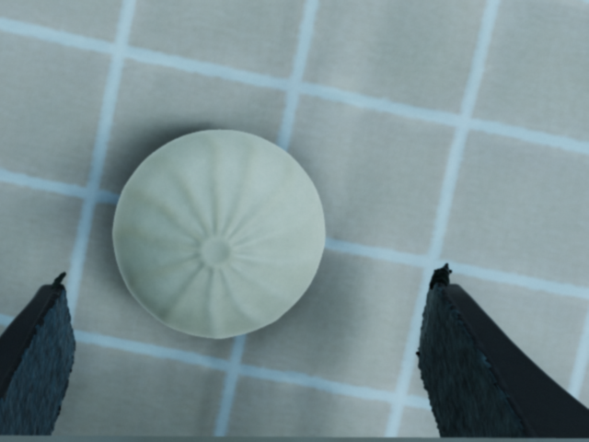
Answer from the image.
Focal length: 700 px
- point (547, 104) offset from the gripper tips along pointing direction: 0.053 m.
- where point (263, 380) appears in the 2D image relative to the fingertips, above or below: Below.
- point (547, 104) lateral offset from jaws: Right: 0.081 m.
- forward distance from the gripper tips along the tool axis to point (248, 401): 0.009 m.
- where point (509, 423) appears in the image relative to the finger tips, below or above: Below.
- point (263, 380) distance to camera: 0.192 m.
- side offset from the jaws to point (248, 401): Right: 0.001 m.
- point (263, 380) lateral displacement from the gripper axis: Right: 0.005 m.
